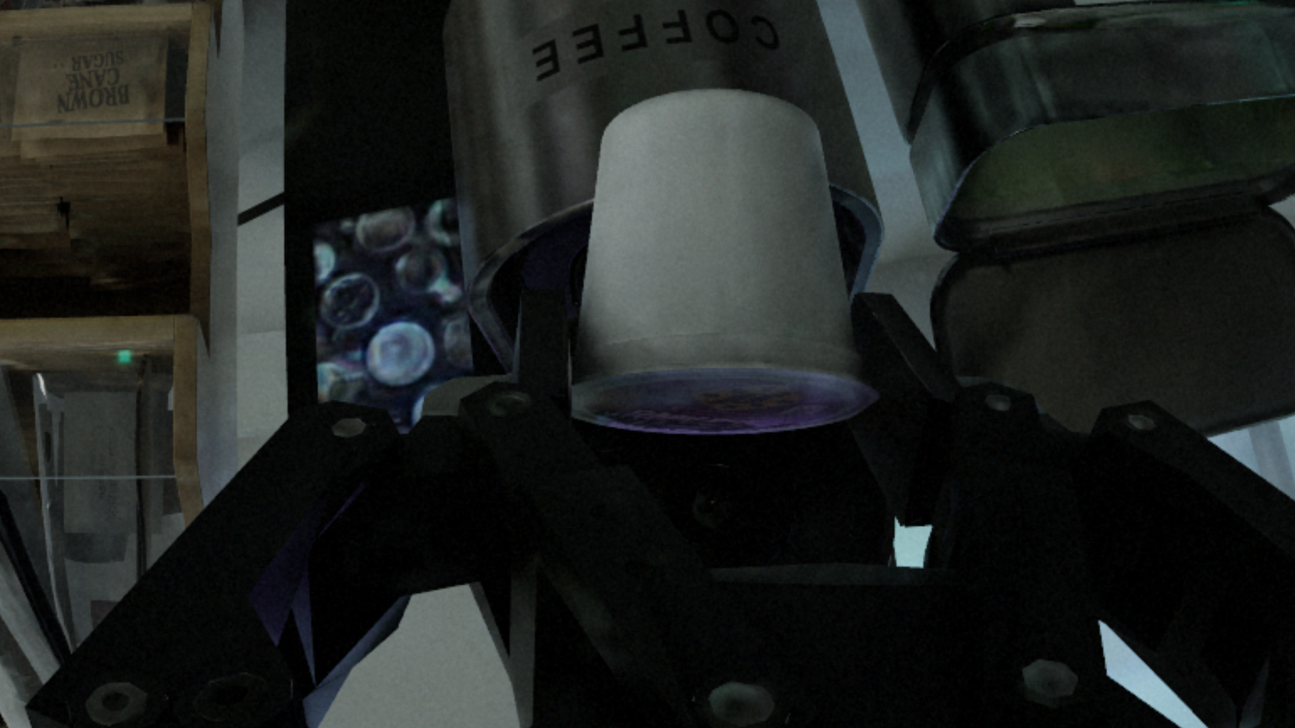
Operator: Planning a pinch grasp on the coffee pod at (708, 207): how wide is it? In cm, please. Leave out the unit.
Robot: 3.8
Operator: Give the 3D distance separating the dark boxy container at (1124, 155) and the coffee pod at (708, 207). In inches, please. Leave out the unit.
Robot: 17.4
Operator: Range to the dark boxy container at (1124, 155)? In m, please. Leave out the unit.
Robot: 0.475
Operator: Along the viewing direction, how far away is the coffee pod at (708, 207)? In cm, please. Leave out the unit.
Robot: 14.5
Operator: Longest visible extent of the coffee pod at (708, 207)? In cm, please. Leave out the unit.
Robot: 5.5
